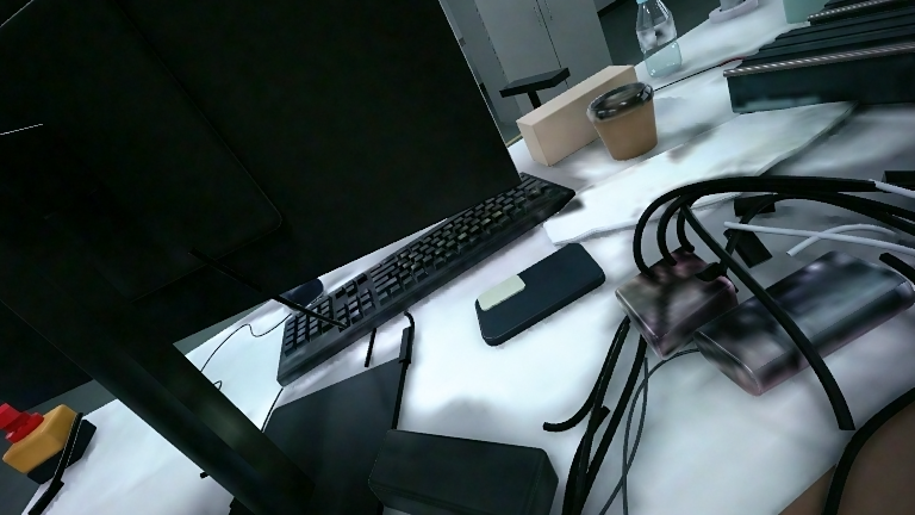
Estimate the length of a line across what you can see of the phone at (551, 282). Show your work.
Real size ≈ 12.6 cm
Opposite edges: (479, 326), (593, 258)
Size in pixels = √((593 − 479)² + (326 − 258)²) = 133 px
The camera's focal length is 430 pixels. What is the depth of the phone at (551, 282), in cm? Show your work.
Distance = focal length × real size / size in pixels = 430 × 12.6 / 133 = 40.7 cm
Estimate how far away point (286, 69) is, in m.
0.260
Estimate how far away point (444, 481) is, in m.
0.270
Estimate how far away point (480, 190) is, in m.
0.295
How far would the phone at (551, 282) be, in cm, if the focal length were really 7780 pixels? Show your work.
Distance = focal length × real size / size in pixels = 7780 × 12.6 / 133 = 737.1 cm
